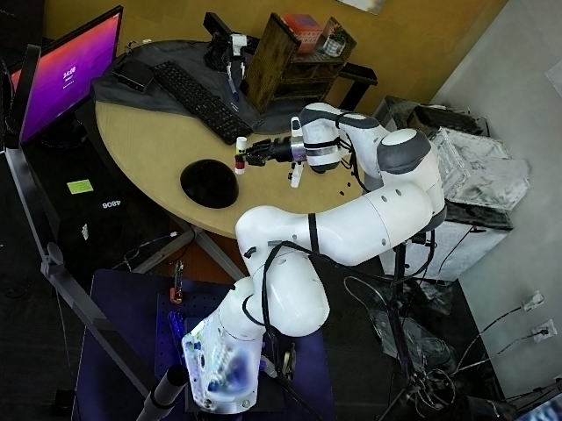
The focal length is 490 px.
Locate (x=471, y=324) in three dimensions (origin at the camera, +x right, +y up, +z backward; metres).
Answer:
(1.028, -0.617, -2.645)

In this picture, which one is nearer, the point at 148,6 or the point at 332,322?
the point at 332,322

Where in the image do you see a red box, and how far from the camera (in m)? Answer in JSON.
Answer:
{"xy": [301, 27], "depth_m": 1.759}

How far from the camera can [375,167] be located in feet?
3.64

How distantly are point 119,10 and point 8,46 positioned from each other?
1.36 metres

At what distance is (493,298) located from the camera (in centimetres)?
255.1

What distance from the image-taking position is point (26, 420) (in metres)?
1.62

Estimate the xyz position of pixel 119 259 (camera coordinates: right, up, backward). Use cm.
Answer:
(-69.9, -21.1, -213.1)

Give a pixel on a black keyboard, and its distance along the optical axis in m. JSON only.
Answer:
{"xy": [203, 103], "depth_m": 1.825}

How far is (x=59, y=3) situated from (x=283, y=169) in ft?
5.46

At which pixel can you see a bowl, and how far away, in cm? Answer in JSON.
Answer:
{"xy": [197, 177], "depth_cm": 153.1}

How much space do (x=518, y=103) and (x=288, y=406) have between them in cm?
218.9

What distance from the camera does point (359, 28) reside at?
2.85m

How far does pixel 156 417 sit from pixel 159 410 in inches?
1.08

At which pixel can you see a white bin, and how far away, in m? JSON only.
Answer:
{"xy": [470, 174], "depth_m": 2.313}

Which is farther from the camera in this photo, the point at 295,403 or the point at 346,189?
the point at 346,189

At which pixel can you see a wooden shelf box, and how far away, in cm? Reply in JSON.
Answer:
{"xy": [314, 68], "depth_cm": 189.3}

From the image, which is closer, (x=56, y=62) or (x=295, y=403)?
(x=295, y=403)

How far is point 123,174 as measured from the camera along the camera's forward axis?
2.43 m

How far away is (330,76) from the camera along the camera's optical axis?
199.3 centimetres

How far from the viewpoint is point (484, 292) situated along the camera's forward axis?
2612 mm

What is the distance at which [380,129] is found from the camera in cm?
114.2
